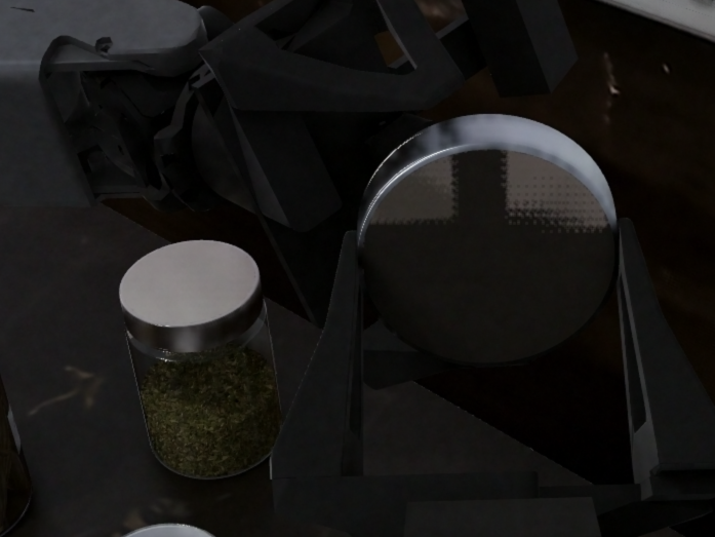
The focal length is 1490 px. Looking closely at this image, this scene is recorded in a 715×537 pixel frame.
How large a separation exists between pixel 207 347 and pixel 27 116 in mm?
221

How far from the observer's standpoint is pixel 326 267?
52.8 cm

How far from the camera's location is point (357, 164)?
0.524 metres

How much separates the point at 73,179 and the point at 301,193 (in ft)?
0.578

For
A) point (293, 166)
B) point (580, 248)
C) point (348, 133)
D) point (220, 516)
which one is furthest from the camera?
point (220, 516)

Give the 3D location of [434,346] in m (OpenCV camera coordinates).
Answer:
(0.023, 0.024, 0.453)

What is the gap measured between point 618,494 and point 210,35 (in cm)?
26.7

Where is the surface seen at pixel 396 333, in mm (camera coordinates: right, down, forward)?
(12, 20, 451)

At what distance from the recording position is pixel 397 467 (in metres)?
0.844

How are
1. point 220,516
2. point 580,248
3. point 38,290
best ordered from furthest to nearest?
point 38,290 → point 220,516 → point 580,248

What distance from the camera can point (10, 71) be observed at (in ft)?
1.916

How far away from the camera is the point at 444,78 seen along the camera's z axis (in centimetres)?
42.0

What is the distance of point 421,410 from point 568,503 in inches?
21.43

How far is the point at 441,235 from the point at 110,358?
0.543 m

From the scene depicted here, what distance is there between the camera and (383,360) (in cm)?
50.2

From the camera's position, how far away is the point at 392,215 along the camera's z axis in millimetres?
429

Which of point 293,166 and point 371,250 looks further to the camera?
point 293,166

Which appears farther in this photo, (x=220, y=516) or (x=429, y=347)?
(x=220, y=516)

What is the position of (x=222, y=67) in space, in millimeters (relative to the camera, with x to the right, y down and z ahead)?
(-41, -62, 455)

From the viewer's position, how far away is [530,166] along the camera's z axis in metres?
0.419

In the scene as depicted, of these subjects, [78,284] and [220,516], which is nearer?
[220,516]

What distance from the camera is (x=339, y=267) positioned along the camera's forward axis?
432 mm

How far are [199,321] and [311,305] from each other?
10.20 inches
